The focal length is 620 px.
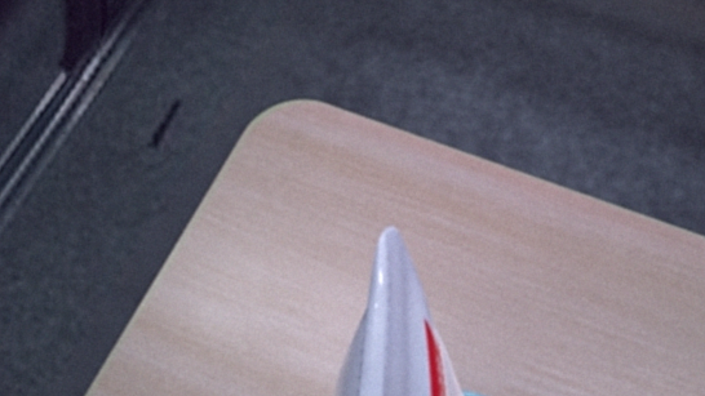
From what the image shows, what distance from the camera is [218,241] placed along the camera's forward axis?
0.935ft

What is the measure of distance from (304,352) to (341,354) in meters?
0.016

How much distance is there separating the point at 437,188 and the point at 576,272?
73 millimetres

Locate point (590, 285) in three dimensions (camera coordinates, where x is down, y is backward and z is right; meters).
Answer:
(0.038, -0.256, 0.102)

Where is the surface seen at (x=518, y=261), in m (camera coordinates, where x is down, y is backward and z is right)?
(0.028, -0.265, 0.073)

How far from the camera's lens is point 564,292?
10.09 inches

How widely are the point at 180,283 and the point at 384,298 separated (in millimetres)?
220

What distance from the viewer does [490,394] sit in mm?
242

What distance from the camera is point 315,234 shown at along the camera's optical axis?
0.923ft

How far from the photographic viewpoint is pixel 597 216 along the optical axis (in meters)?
0.270

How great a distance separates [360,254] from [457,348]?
59 millimetres

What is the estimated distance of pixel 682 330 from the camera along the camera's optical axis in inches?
9.58

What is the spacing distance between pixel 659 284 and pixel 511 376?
0.249 ft

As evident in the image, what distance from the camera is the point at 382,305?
74mm

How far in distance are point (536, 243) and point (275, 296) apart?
0.116 m

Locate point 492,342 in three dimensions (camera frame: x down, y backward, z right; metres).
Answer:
(0.060, -0.251, 0.058)

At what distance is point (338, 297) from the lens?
0.267 metres

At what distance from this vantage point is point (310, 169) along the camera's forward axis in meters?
0.296
